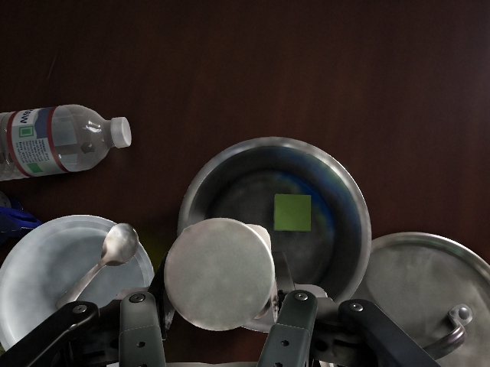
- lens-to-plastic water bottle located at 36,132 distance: 34.0 cm
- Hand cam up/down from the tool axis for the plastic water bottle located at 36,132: Up
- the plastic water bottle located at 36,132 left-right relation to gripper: Left
